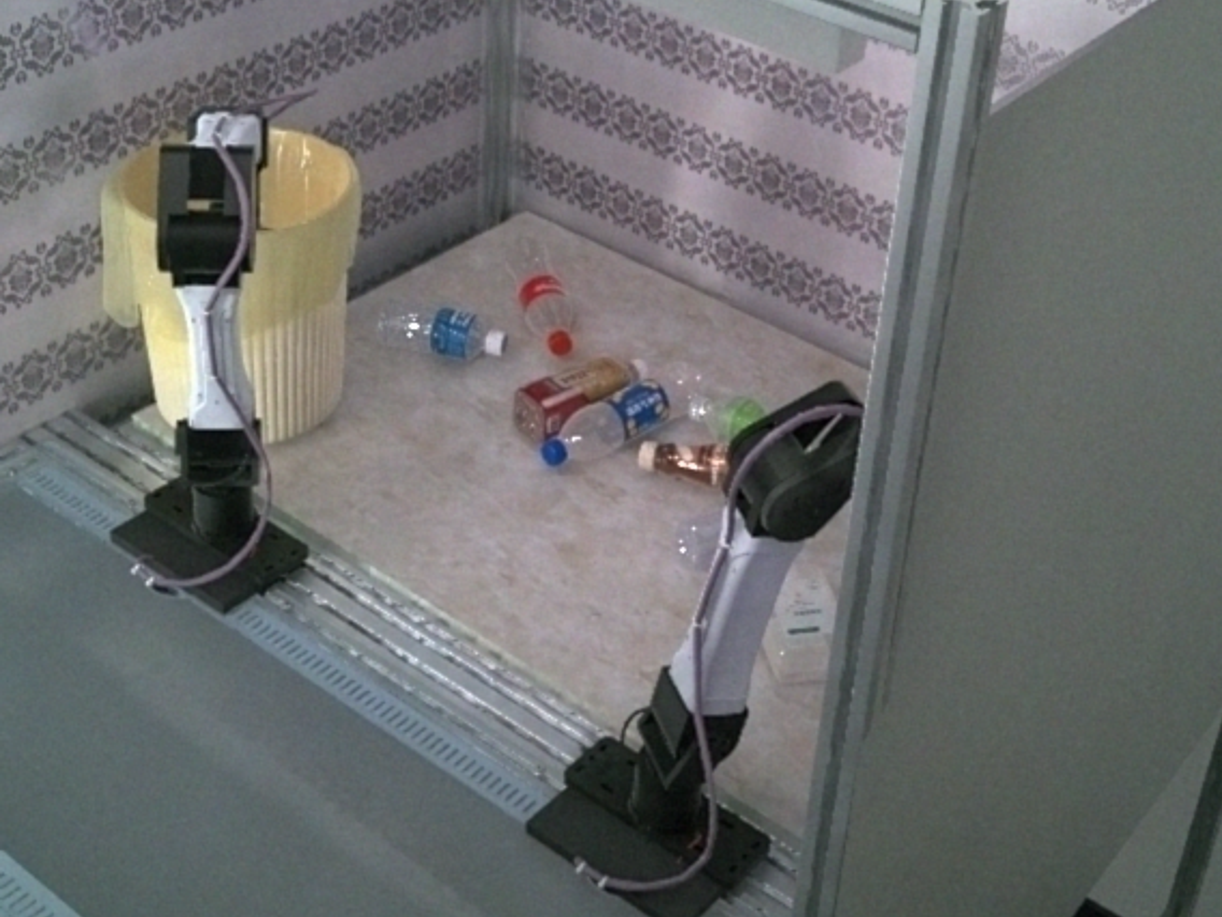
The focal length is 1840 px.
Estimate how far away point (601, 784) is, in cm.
172.1
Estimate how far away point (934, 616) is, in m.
1.116
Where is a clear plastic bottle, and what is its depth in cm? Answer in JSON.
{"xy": [439, 328], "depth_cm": 230.6}
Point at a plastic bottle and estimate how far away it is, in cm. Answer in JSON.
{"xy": [592, 435], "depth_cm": 214.9}
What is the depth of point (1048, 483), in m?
1.205
